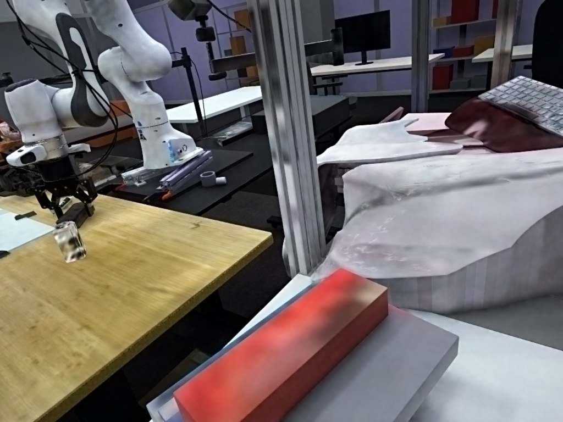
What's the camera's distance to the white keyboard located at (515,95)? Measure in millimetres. The camera is 811 mm from the white keyboard located at (515,95).
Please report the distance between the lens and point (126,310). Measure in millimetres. About 602 mm.
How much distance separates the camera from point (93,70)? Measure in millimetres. Approximately 896 mm.
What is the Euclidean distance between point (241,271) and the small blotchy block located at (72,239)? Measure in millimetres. The distance is about 1293 mm.
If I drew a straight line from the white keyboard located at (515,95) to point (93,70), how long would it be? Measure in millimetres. Just about 987 mm.
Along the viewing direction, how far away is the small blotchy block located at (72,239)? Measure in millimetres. It's roughly 765 mm from the lens.
